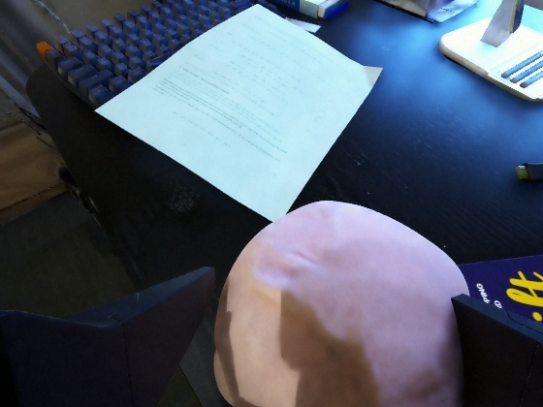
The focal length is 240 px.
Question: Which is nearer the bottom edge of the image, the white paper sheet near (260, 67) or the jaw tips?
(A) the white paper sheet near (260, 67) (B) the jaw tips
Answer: B

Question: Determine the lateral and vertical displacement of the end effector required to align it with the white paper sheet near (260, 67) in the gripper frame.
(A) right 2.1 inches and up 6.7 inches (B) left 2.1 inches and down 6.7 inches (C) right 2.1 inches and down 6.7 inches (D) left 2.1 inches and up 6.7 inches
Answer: D

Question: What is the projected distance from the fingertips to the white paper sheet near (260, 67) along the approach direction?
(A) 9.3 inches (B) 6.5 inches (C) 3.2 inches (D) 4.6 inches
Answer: A

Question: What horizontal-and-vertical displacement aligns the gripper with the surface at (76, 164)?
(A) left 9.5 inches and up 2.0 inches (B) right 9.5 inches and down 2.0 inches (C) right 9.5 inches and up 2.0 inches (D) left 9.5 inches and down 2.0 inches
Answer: A

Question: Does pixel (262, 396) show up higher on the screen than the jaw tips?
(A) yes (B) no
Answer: B

